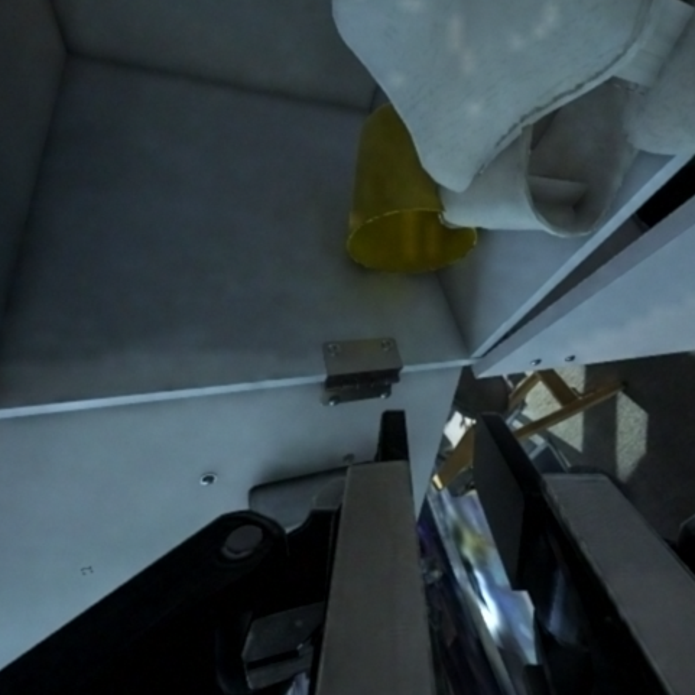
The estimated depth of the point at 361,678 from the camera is 3.1 cm.
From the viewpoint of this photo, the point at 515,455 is 7.7 cm away.
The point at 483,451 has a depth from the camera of 9.3 cm.
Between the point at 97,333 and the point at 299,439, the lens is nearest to the point at 97,333.
